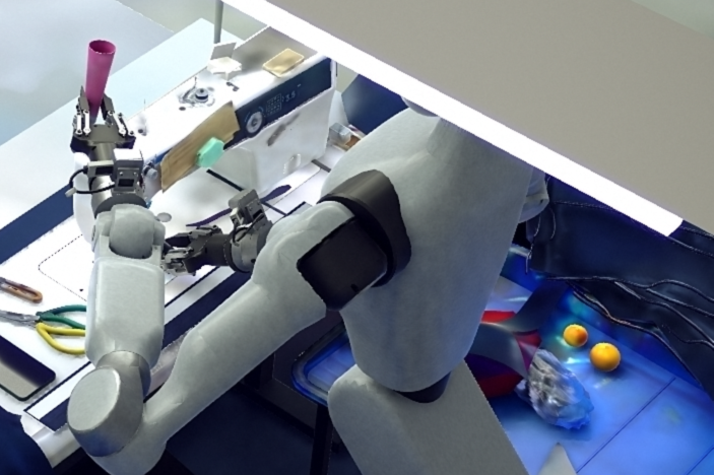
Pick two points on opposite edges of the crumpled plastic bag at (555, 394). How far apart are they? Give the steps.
True span ≈ 9.2 cm
Opposite edges: (538, 414), (574, 373)
Apparent span = √((574 − 538)² + (414 − 373)²) = 55 px
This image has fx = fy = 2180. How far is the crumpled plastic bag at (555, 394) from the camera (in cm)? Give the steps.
Distance = focal length × true span / apparent span = 2180 × 9.2 / 55 = 364.7 cm
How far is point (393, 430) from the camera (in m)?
3.01
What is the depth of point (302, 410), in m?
4.14
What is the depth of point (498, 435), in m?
3.10
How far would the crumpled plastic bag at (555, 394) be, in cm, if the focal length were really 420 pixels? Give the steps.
Distance = focal length × true span / apparent span = 420 × 9.2 / 55 = 70.3 cm
